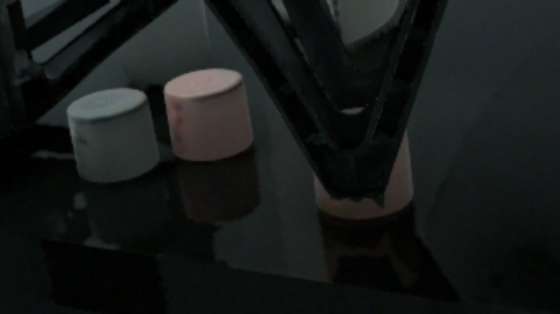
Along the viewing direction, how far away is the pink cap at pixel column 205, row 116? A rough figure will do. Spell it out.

Thirty-one centimetres

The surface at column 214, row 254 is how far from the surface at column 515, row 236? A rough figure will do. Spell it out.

Seven centimetres

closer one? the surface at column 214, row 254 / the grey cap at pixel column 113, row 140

The surface at column 214, row 254

